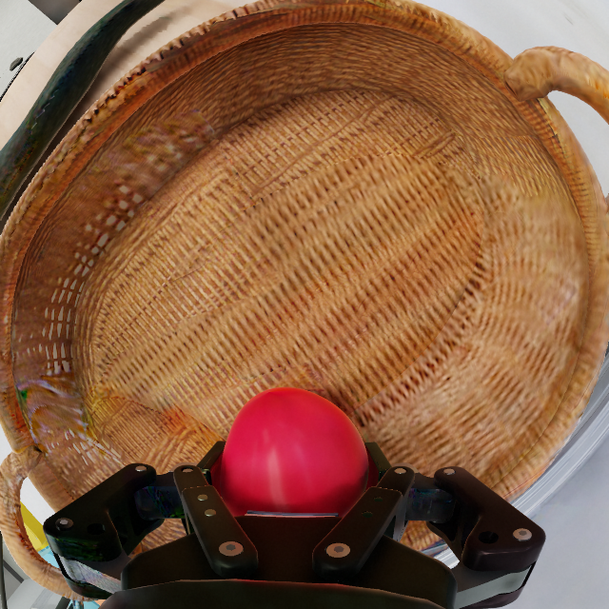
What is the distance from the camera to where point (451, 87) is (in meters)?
0.12

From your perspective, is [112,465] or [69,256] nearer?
[69,256]

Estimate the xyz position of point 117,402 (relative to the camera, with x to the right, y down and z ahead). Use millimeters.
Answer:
(-129, 68, 172)

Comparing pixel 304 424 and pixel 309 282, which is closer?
pixel 304 424

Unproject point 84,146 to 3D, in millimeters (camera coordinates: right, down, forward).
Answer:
(-96, -69, 93)

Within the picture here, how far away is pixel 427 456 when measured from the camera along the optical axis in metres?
0.15

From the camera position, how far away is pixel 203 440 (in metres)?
0.17

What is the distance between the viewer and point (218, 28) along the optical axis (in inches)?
3.29

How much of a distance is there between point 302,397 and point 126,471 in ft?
0.27

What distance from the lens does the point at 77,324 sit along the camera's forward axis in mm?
164

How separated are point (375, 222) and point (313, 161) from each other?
0.154ft

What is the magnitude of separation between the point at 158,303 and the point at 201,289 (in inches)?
1.21

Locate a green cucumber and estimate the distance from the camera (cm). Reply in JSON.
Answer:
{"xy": [53, 98], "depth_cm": 12.3}

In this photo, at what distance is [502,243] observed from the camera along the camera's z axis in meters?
0.15

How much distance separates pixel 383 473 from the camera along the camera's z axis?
10.8 centimetres

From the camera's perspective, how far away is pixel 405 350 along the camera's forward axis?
162 mm

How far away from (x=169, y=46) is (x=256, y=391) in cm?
17.9
